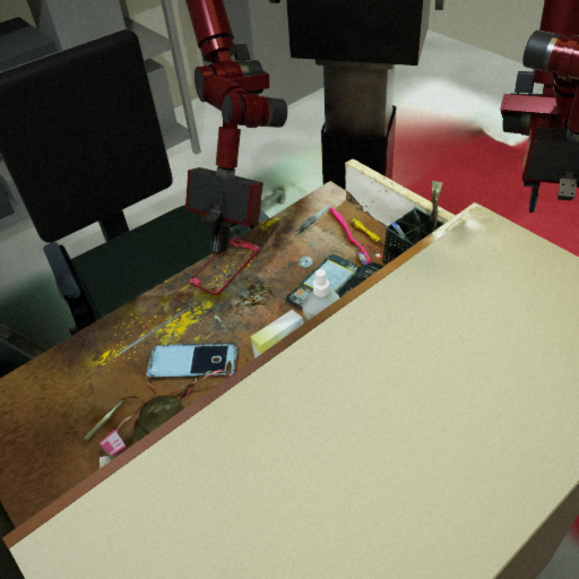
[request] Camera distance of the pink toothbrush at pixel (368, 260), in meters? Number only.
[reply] 1.26
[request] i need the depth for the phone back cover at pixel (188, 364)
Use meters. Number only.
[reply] 1.10
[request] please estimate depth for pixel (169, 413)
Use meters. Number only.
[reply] 0.99
